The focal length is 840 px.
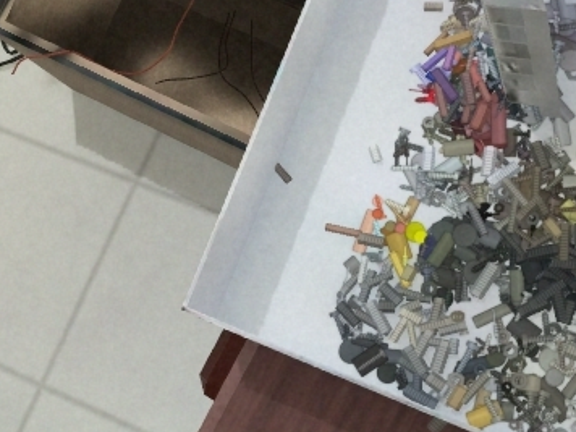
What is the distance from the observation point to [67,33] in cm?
124.2

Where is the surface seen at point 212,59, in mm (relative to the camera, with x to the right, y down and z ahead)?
(-108, -229, 1264)

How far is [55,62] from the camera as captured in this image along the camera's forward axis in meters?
1.095

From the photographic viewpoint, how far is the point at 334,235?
37.0cm

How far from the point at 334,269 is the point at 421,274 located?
0.038 meters

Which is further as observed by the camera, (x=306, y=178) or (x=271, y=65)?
(x=271, y=65)

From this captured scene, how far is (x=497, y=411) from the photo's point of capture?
33.4 centimetres

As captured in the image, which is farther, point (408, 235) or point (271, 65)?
point (271, 65)

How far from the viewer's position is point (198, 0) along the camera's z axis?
122.7cm

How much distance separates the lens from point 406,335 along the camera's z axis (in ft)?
1.152

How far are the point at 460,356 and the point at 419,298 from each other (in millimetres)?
30

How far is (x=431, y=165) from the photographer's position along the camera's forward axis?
1.193 ft

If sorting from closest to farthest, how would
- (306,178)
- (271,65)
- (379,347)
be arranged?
(379,347) → (306,178) → (271,65)

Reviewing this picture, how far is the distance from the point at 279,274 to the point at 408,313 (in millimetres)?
61

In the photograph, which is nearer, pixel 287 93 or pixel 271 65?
pixel 287 93

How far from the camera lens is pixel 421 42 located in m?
0.381

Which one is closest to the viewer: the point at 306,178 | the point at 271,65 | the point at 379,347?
the point at 379,347

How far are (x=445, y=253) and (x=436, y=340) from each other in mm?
38

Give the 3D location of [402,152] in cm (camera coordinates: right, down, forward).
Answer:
(5.0, -2.8, 37.1)

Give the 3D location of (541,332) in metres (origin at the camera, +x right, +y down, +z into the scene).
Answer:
(0.104, 0.048, 0.337)

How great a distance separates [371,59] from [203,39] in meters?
0.924

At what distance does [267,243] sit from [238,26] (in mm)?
917

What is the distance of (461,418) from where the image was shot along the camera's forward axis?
1.105 ft
